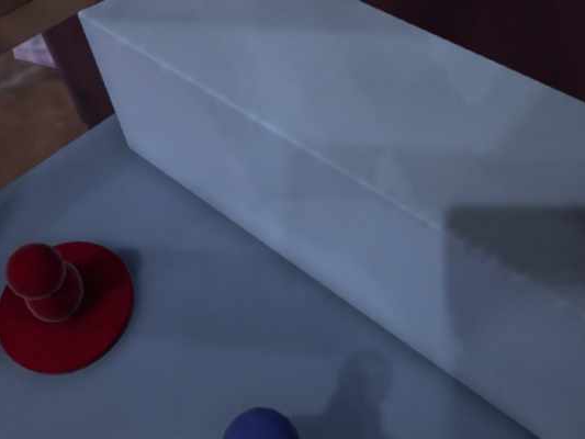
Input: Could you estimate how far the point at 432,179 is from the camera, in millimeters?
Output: 100 mm or so.
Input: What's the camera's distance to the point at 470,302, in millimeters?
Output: Maybe 104 mm.
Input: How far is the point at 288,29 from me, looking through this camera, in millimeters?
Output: Depth: 127 mm.
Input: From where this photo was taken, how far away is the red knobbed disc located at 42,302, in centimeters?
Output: I'd say 12.2 cm.
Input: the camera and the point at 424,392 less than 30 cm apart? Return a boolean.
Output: true
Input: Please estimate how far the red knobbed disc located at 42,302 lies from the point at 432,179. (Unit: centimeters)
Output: It comes to 10.5 cm.
